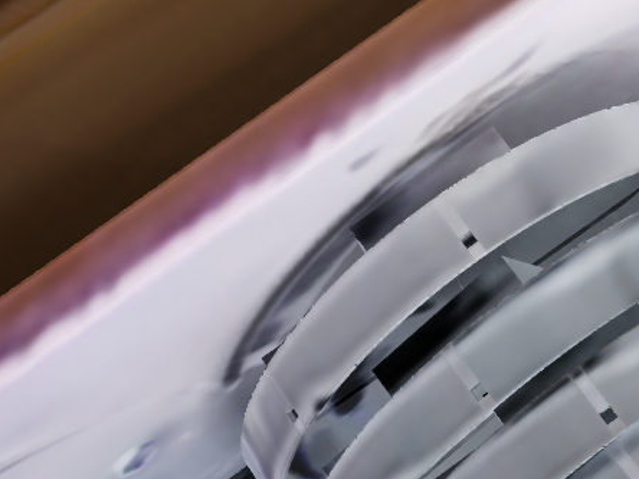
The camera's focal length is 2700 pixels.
distance camera to pixel 621,420 - 427mm
distance camera to pixel 363,414 - 497mm
pixel 583,309 camera distance - 432mm
farther of pixel 196,143 and pixel 618,288 - pixel 196,143
